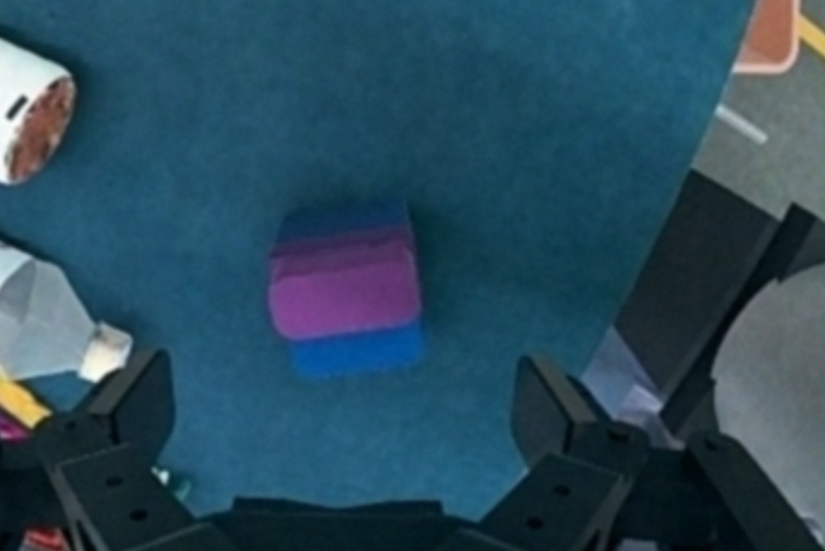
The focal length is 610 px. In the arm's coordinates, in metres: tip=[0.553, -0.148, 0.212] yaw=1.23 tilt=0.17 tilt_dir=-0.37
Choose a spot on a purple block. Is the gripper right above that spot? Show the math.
Purple block: pixel (342, 299)
Going straight down, the gripper lands at: (350, 185)
Offset right in the picture ≈ -0.002 m
Offset up in the picture ≈ -0.026 m
Picture right, in the arm's axes = (cos(yaw), sin(yaw)) = (cos(1.23), sin(1.23)) = (0.334, 0.942)
Picture up, in the arm's axes = (-sin(yaw), cos(yaw)) = (-0.942, 0.334)
Move = offset right * picture right + offset up * picture up = -0.002 * (0.334, 0.942) + (-0.026) * (-0.942, 0.334) = (0.024, -0.011) m
Goal = tip + move = (0.553, -0.148) + (0.024, -0.011) = (0.577, -0.159) m
Distance to move = sqrt(0.024^2 + (-0.011)^2) = 0.026 m
Lined up (within 0.02 m)? 0.026 >= 0.02, so no
